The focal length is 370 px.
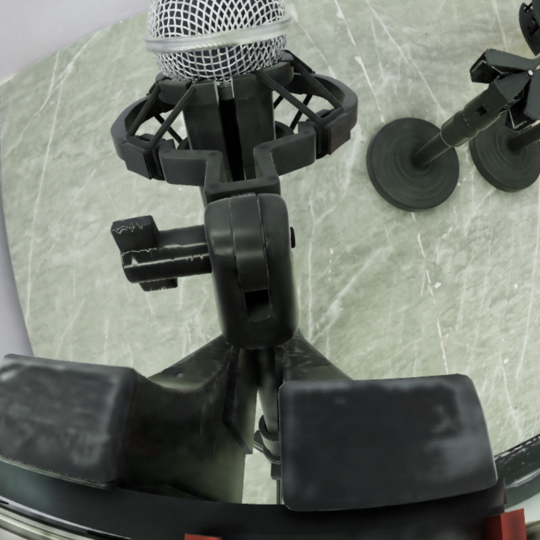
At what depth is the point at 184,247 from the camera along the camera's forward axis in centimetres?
7.0

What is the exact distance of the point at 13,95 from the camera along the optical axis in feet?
1.342

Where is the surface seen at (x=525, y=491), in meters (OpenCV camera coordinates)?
(0.376, 0.333, 0.382)

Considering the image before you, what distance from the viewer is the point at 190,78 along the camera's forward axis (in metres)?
0.109

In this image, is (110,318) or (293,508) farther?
(110,318)

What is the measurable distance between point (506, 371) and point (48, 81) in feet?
2.386

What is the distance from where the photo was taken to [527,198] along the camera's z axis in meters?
0.378

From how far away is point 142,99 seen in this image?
5.68 inches

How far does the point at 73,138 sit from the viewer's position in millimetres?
405

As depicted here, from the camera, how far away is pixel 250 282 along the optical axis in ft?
0.230

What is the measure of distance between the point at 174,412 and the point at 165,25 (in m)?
0.106

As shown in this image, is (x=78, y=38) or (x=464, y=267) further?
(x=78, y=38)

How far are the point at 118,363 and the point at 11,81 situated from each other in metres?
0.447

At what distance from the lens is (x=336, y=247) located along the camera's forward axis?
0.392 metres

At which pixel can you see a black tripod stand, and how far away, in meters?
(262, 259), 0.067 meters

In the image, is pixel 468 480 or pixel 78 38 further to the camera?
pixel 78 38

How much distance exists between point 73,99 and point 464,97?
1.654 feet

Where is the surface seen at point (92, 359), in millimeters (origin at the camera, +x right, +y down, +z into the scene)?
(-219, 110, 408)
